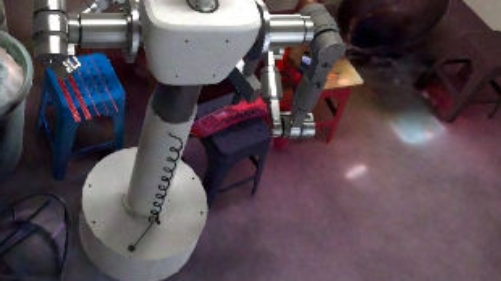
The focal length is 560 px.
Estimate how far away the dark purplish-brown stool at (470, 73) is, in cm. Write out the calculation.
Physical size ≈ 43.3 cm
Edges: (447, 50), (500, 103)
Apparent size = √((500 − 447)² + (103 − 50)²) = 75 px
Distance from the camera = focal length × physical size / apparent size = 560 × 43.3 / 75 = 323.3 cm
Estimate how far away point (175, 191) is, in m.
2.288
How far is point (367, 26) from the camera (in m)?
3.309
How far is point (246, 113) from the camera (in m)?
2.363
